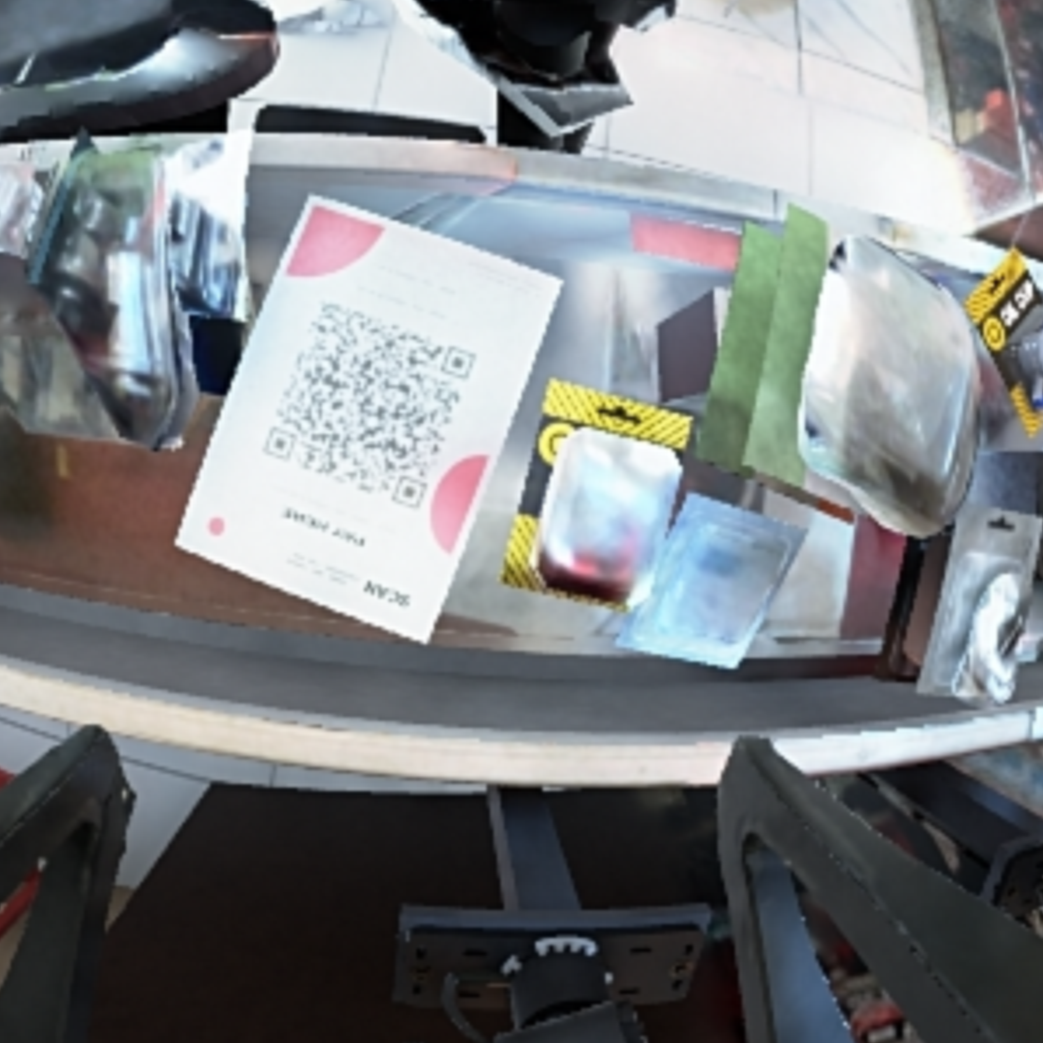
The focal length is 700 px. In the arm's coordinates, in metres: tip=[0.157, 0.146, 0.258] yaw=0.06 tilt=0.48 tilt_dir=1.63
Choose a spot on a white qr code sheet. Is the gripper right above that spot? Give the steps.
White qr code sheet: pixel (390, 390)
Going straight down, the gripper lands at: (431, 542)
Offset right in the image ≈ -0.024 m
Offset up in the image ≈ 0.085 m
Image right, in the arm's axes = (cos(yaw), sin(yaw)) = (cos(0.06), sin(0.06)) = (0.998, 0.060)
Image up, in the arm's axes = (-sin(yaw), cos(yaw)) = (-0.060, 0.998)
Move = offset right × image right + offset up × image up = -0.024 × (0.998, 0.060) + 0.085 × (-0.060, 0.998) = (-0.029, 0.083) m
Target = tip + move = (0.157, 0.146) + (-0.029, 0.083) = (0.128, 0.229) m
Length of the move = √((-0.029)² + 0.083²) = 0.088 m
Lined up (within 0.02 m)? 0.088 ≥ 0.02, so no
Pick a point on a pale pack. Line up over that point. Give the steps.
Pale pack: pixel (687, 617)
Going straight down, the gripper lands at: (431, 542)
Offset right in the image ≈ 0.144 m
Offset up in the image ≈ -0.042 m
Image right, in the arm's axes = (cos(yaw), sin(yaw)) = (cos(0.06), sin(0.06)) = (0.998, 0.060)
Image up, in the arm's axes = (-sin(yaw), cos(yaw)) = (-0.060, 0.998)
Move = offset right × image right + offset up × image up = 0.144 × (0.998, 0.060) + (-0.042) × (-0.060, 0.998) = (0.146, -0.033) m
Target = tip + move = (0.157, 0.146) + (0.146, -0.033) = (0.303, 0.113) m
Length of the move = √(0.146² + (-0.033)²) = 0.150 m
Already lined up (within 0.02 m)? 0.150 ≥ 0.02, so no
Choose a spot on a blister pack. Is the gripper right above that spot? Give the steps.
Blister pack: pixel (838, 348)
Going straight down, the gripper lands at: (431, 542)
Offset right in the image ≈ 0.191 m
Offset up in the image ≈ 0.100 m
Image right, in the arm's axes = (cos(yaw), sin(yaw)) = (cos(0.06), sin(0.06)) = (0.998, 0.060)
Image up, in the arm's axes = (-sin(yaw), cos(yaw)) = (-0.060, 0.998)
Move = offset right × image right + offset up × image up = 0.191 × (0.998, 0.060) + 0.100 × (-0.060, 0.998) = (0.185, 0.111) m
Target = tip + move = (0.157, 0.146) + (0.185, 0.111) = (0.342, 0.257) m
Length of the move = √(0.185² + 0.111²) = 0.216 m
Lined up (within 0.02 m)? 0.216 ≥ 0.02, so no
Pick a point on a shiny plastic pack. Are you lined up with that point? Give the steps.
Shiny plastic pack: pixel (124, 288)
Going straight down, the gripper lands at: (431, 542)
Offset right in the image ≈ -0.165 m
Offset up in the image ≈ 0.135 m
Image right, in the arm's axes = (cos(yaw), sin(yaw)) = (cos(0.06), sin(0.06)) = (0.998, 0.060)
Image up, in the arm's axes = (-sin(yaw), cos(yaw)) = (-0.060, 0.998)
Move = offset right × image right + offset up × image up = -0.165 × (0.998, 0.060) + 0.135 × (-0.060, 0.998) = (-0.173, 0.125) m
Target = tip + move = (0.157, 0.146) + (-0.173, 0.125) = (-0.016, 0.271) m
Length of the move = √((-0.173)² + 0.125²) = 0.213 m
Lined up (within 0.02 m)? 0.213 ≥ 0.02, so no
